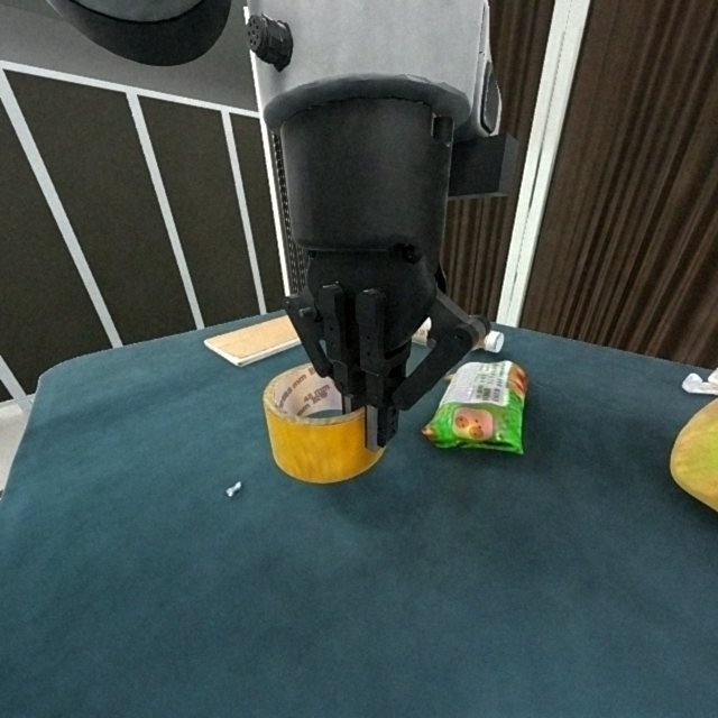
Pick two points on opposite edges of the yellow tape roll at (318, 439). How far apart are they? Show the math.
Physical span ≈ 9.7 cm
Edges: (286, 370), (344, 480)
Span in pixels = √((344 − 286)² + (480 − 370)²) = 124 px
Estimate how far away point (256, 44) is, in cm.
8.4
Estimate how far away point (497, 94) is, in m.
0.146
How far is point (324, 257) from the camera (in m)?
0.153
